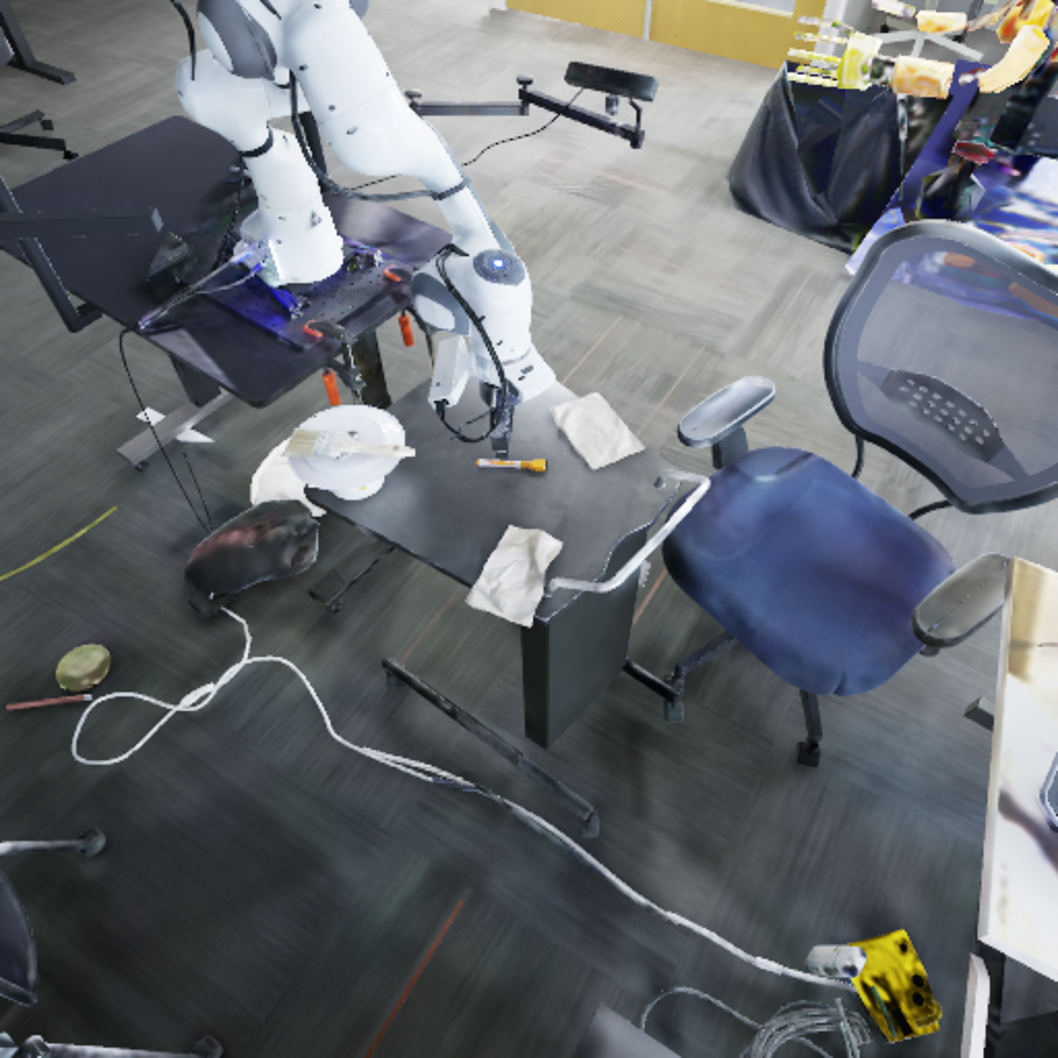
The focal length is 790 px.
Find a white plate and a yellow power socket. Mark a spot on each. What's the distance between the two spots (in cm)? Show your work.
White plate: pixel (323, 472), depth: about 122.7 cm
Yellow power socket: pixel (899, 970), depth: about 145.1 cm
Offset across the image: about 134.8 cm
Depth offset = 145.1 - 122.7 = 22.4 cm
Straight-line distance = sqrt(offset across the image^2 + depth offset^2) = sqrt(134.8^2 + 22.4^2) = 136.6 cm
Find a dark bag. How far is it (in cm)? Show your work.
Pixel: (230, 558)
Edges: (188, 583), (315, 520)
Size in pixels = sqrt((315 - 188)^2 + (583 - 520)^2) = 142 px
Actual size: about 35.6 cm
Distance = focal length * actual size / size in pixels = 790 * 35.6 / 142 = 198.1 cm
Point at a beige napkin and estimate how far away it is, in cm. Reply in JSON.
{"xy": [507, 596], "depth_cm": 118.0}
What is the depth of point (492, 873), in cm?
160.7
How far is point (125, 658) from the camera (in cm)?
192.5
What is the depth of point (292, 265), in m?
1.471
